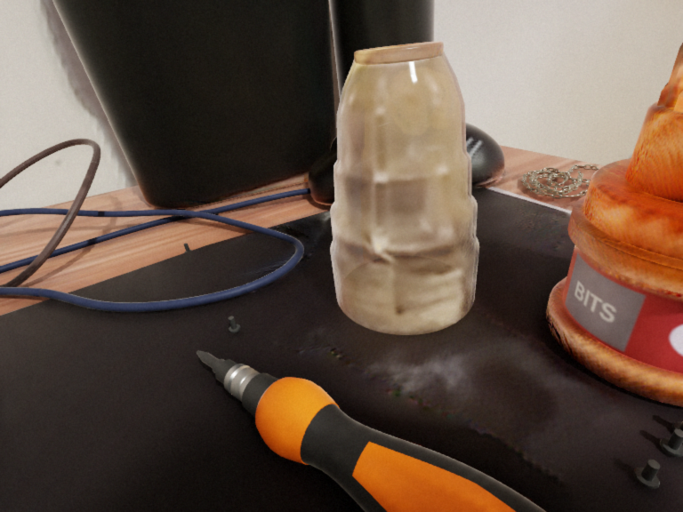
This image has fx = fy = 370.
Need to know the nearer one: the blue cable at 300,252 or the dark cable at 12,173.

The blue cable.

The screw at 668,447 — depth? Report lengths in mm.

81 millimeters.

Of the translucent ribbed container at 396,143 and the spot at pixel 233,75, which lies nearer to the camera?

The translucent ribbed container at 396,143.

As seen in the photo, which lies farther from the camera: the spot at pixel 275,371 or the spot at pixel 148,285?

The spot at pixel 148,285.

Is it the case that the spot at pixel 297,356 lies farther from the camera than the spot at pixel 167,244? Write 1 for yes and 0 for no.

0

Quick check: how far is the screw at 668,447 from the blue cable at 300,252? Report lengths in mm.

137 millimeters.

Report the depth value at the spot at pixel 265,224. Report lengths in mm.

217 millimeters.

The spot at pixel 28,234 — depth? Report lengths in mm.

243 millimeters.

